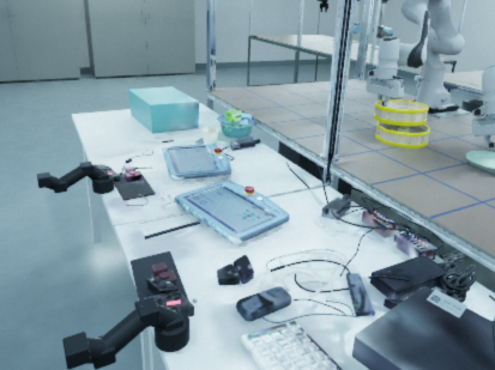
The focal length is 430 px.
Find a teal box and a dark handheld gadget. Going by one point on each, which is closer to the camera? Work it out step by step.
Teal box: at (157, 102), depth: about 197.3 cm
Dark handheld gadget: at (267, 301), depth: about 93.6 cm
Depths: 93.6 < 197.3
Closer to the camera: dark handheld gadget
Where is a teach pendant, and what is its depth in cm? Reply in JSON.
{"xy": [216, 204], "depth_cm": 132.3}
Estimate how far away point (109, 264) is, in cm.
228.1
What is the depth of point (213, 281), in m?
1.02
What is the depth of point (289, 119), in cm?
207.4
